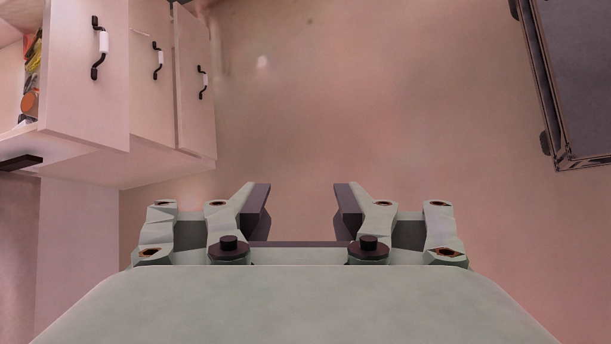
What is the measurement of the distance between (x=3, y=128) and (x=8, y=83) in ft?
0.302

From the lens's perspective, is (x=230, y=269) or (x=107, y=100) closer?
(x=230, y=269)

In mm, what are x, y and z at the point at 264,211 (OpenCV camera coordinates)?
(-21, 19, 193)

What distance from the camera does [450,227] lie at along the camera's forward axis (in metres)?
0.116

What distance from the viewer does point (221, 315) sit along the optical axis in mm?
62

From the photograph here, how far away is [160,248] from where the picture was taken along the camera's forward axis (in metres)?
0.099

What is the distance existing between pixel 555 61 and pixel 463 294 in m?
0.676

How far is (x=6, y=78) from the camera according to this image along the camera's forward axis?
75.1 centimetres

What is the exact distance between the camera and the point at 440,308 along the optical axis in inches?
2.52

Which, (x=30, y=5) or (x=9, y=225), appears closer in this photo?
(x=9, y=225)

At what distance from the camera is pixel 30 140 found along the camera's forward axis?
577 millimetres

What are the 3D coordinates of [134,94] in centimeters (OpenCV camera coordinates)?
(-40.8, -18.6, 92.7)

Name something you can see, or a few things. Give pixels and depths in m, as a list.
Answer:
- round container [35, 106]: 0.659 m

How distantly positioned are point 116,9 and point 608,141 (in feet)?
2.642

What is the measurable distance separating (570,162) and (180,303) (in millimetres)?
693

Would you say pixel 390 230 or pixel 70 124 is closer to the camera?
pixel 390 230

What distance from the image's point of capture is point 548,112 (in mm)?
683

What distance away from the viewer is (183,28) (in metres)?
1.136
